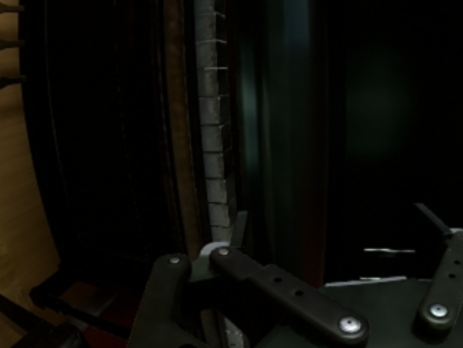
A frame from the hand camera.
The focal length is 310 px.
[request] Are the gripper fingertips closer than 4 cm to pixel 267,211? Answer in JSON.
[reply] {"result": false}
